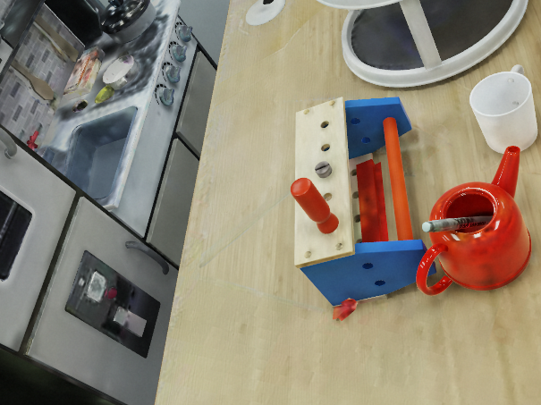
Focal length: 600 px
Please tell me the depth of the red teapot near (x=507, y=234) as seen from the camera.
(1) 62 cm (2) 19 cm (3) 34 cm (4) 11 cm
(1) 62 cm
I need the actual distance from the slender grey cylinder near (x=463, y=222) to the white mug near (x=500, y=96), not the on-screen one.
(1) 22 cm (2) 13 cm
(1) 22 cm
Is the white mug near (x=500, y=96) nearer to the camera than the slender grey cylinder near (x=463, y=222), or the other way round?
(1) the slender grey cylinder (2) the white mug
(1) the slender grey cylinder
what is distance of the point at (x=86, y=156) to the camera
(1) 209 cm (2) 79 cm (3) 341 cm (4) 128 cm
(4) 128 cm
closer one? the point at (x=443, y=110) / the red toy peg near (x=318, y=210)
(1) the red toy peg near (x=318, y=210) (2) the point at (x=443, y=110)
(1) the red toy peg near (x=318, y=210)
I want to know how far the point at (x=414, y=153) is from the camera.
(1) 84 cm (2) 144 cm
(1) 84 cm
From this vantage point, how far off is the point at (x=92, y=147)?
(1) 35 cm (2) 131 cm (3) 253 cm (4) 68 cm
(2) 131 cm
Depth to the point at (x=471, y=265), please.
(1) 29 cm (2) 140 cm (3) 306 cm (4) 64 cm
(4) 64 cm
